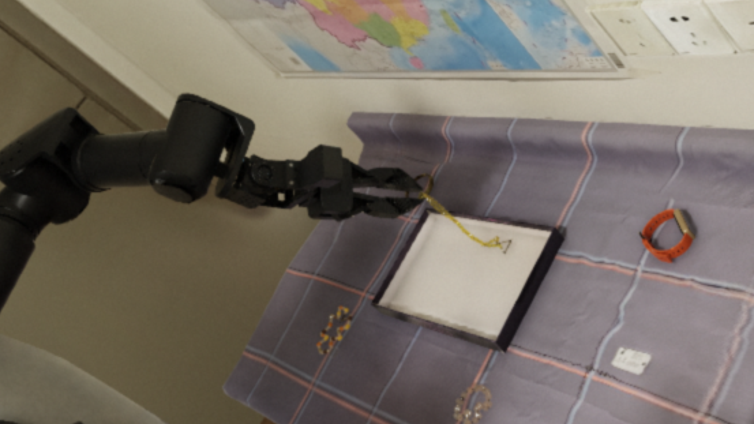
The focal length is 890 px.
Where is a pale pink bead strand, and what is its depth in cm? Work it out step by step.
Pixel: (465, 413)
Edges: (459, 421), (485, 387)
Size in the image = √((485 − 459)² + (421 − 387)²) = 43 px
Actual size ≈ 5.9 cm
Depth = focal length × actual size / size in the image = 890 × 5.9 / 43 = 122.1 cm
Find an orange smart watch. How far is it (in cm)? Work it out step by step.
Pixel: (664, 217)
Edges: (650, 253), (685, 218)
Size in the image = √((685 − 650)² + (253 − 218)²) = 49 px
Actual size ≈ 6.3 cm
Depth = focal length × actual size / size in the image = 890 × 6.3 / 49 = 114.4 cm
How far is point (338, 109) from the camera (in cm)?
191.2
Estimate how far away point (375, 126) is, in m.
1.768
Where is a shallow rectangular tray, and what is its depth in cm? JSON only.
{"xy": [428, 295], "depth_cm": 142.5}
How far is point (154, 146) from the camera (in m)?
1.138
